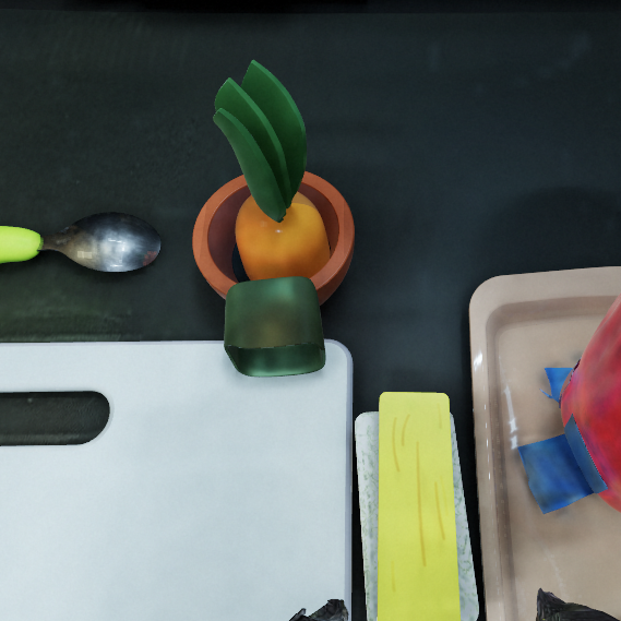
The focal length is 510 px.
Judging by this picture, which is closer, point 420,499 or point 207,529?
point 420,499

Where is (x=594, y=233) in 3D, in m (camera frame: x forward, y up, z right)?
(0.232, 0.038, 0.140)

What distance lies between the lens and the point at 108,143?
0.943 feet

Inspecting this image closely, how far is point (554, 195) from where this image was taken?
243mm

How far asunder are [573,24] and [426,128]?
124 mm

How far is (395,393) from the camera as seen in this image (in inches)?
7.06

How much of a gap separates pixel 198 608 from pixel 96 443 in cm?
7.4

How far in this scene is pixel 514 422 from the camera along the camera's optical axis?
0.20 metres

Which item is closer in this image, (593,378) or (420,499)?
(593,378)

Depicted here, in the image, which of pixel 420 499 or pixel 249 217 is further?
pixel 249 217

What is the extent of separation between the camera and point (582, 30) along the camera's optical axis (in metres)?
0.29

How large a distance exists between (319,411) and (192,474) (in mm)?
53

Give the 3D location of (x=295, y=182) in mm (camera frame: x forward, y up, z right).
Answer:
(185, 46, -4)

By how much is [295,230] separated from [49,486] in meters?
0.13

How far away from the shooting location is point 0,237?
9.80 inches

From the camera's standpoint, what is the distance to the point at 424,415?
6.88 inches

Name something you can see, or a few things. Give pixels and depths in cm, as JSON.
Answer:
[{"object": "yellow block", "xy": [406, 422], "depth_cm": 17.4}]

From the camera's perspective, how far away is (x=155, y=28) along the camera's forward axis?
1.056ft
